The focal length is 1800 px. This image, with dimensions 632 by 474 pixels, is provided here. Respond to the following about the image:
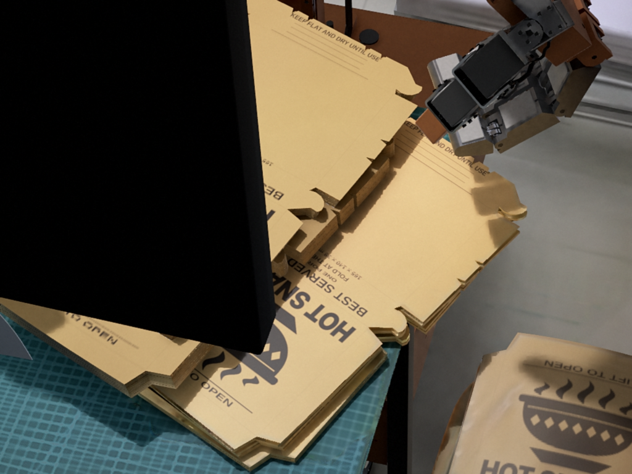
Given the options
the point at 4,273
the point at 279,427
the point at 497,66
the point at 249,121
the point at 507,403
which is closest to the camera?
the point at 249,121

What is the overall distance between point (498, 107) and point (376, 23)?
928mm

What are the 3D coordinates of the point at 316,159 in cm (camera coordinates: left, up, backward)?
(-0.1, 7.3, -169.3)

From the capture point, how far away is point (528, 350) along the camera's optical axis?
1703 millimetres

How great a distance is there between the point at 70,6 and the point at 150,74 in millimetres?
53

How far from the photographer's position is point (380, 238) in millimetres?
1684

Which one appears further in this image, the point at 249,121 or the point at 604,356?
the point at 604,356

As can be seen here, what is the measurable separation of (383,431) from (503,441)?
0.57 meters

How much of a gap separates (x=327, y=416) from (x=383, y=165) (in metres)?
0.26

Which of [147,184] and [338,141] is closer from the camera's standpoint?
[147,184]

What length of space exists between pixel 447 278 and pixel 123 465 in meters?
0.34

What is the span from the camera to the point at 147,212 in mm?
970

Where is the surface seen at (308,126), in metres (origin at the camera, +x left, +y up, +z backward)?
(0.007, 0.105, -1.717)

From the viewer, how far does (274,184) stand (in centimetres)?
167.3

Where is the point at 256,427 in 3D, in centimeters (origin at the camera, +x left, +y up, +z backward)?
(5.2, -16.6, -156.7)

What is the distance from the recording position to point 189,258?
99.4cm

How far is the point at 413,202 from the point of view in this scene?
1.71 m

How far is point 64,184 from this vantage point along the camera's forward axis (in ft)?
3.19

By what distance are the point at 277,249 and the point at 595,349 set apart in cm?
32.2

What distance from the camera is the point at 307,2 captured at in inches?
90.77

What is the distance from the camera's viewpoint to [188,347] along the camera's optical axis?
1574 mm

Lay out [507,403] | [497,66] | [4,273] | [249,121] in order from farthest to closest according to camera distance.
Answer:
1. [507,403]
2. [497,66]
3. [4,273]
4. [249,121]

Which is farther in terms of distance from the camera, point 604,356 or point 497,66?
point 604,356
